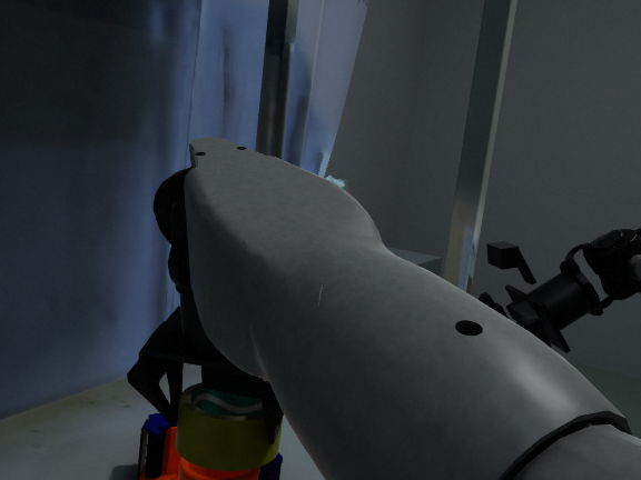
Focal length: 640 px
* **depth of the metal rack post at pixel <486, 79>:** 931 mm
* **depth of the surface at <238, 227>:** 331 mm
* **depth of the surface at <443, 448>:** 206 mm
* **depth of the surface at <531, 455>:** 206 mm
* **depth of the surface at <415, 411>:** 217 mm
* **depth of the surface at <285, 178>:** 389 mm
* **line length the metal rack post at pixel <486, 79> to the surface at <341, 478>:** 802 mm
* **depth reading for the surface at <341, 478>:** 238 mm
